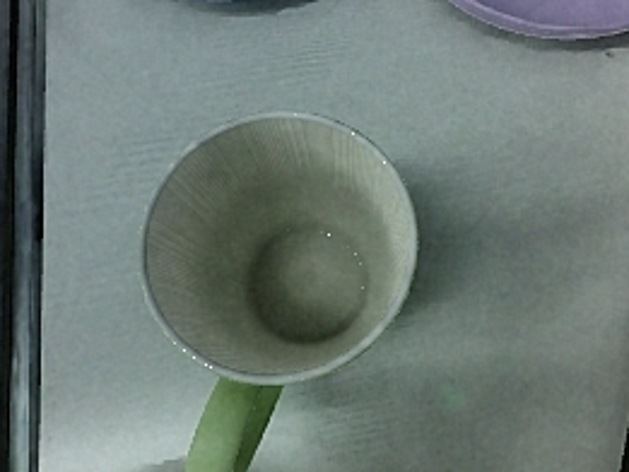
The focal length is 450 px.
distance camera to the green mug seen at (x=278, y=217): 0.220 m.
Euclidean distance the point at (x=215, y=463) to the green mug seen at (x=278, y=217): 0.116 m.
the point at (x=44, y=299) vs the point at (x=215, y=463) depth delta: 0.111 m.
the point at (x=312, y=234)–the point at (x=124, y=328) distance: 0.104 m.
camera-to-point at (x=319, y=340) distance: 0.214 m.
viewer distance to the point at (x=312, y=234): 0.229 m.
